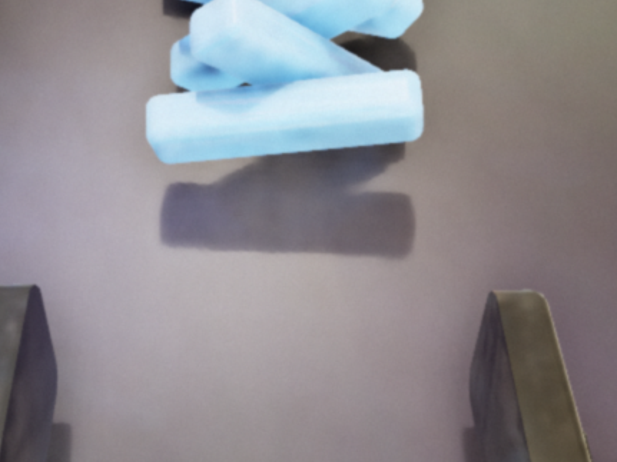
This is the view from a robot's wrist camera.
dist pixel 573,103 to the light blue bars at pixel 319,105? (in inches) A rough figure will do. Number only. 2
Can you tell how far the light blue bars at pixel 319,105 is from the camera? (in inches) A rough figure will do. Number only. 6
Which is closer to where the photo was taken from, pixel 246,90 or pixel 573,103? pixel 246,90
distance camera pixel 179,459
(in inches) A rough figure will do. Number only. 6
